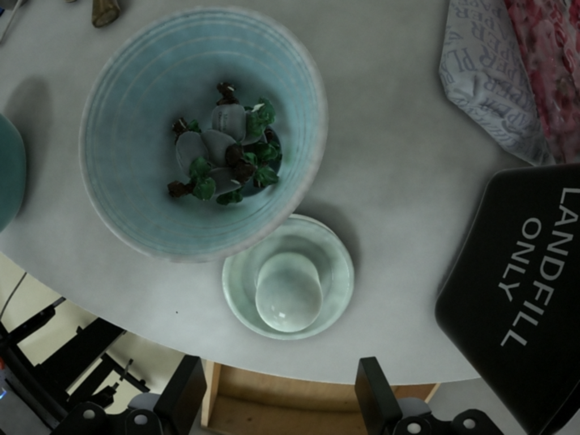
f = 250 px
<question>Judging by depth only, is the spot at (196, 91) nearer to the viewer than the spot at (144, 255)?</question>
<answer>Yes</answer>
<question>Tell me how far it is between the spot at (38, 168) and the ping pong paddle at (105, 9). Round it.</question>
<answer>0.19 meters</answer>
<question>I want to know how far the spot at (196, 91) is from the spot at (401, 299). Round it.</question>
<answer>0.23 meters</answer>
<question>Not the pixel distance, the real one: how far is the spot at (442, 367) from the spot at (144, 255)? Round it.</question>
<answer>0.34 meters</answer>
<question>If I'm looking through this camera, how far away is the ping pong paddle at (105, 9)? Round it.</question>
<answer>0.14 meters</answer>
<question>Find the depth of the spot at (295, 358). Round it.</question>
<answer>0.21 meters</answer>
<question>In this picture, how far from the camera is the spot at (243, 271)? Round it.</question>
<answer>0.19 meters</answer>
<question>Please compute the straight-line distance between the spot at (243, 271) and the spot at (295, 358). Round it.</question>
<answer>0.10 meters</answer>
